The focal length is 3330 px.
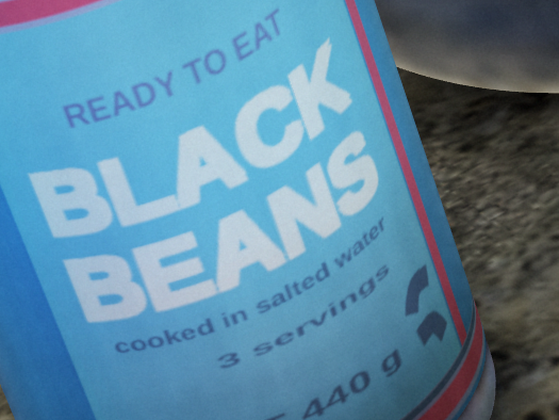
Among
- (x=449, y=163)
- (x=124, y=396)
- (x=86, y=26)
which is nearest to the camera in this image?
(x=86, y=26)

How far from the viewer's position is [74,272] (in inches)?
18.34

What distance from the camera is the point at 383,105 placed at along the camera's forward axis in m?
0.48

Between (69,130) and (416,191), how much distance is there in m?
0.06

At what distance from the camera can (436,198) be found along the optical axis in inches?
19.56

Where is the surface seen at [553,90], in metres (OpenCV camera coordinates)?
(0.047, -0.020, 0.570)

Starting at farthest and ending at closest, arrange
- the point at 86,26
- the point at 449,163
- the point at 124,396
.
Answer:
the point at 449,163 → the point at 124,396 → the point at 86,26

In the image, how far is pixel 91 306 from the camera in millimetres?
468

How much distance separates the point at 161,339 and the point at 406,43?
11.0 centimetres

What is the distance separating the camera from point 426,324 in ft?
1.60

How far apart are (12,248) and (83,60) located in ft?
0.12

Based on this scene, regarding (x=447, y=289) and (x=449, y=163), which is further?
(x=449, y=163)

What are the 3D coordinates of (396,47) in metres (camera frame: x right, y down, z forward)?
(0.020, -0.028, 0.566)

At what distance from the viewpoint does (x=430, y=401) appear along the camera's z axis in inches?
19.33

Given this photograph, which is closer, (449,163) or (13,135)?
(13,135)

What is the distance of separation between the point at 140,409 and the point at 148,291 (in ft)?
0.07

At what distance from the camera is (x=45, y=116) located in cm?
45.2

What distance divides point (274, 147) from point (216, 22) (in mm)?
21

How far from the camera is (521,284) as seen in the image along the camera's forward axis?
0.54 m

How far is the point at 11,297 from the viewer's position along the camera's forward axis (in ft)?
1.56

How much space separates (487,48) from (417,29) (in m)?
0.01

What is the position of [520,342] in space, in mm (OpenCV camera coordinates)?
(38, 21, 525)

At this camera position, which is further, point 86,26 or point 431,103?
point 431,103
